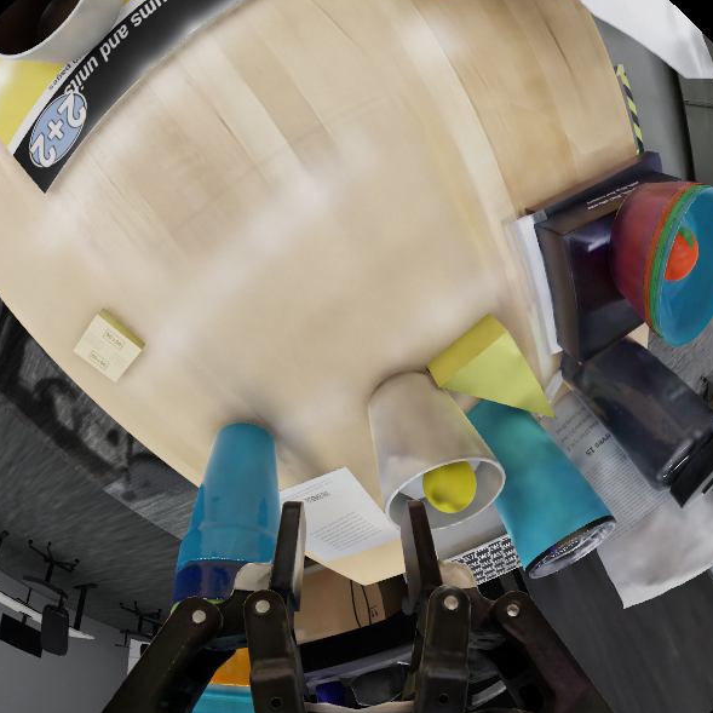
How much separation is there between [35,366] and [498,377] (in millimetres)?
1979

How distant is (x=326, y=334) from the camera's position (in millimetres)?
277

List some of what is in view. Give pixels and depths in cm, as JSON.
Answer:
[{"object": "dark water bottle", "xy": [648, 420], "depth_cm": 21.3}, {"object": "blue bowl", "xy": [676, 317], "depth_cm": 19.9}, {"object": "maroon bowl", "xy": [630, 230], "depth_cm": 17.3}]

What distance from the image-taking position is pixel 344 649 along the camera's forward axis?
102.4cm

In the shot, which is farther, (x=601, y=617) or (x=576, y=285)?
(x=601, y=617)

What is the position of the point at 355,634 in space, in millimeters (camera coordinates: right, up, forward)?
(7, -1116, 1062)

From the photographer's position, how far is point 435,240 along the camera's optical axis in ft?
0.814

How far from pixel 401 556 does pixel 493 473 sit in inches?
15.13

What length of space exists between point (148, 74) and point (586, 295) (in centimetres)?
35.7

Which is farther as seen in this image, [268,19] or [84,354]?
[84,354]

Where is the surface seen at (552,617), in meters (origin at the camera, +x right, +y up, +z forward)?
(0.468, -0.595, 0.541)

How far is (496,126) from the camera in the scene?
0.668ft

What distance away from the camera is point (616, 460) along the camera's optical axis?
27.9 centimetres

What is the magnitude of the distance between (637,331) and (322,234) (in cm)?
39.6

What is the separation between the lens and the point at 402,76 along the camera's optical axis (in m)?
0.179

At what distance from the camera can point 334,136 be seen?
0.198 meters

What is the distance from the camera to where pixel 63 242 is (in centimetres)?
19.1
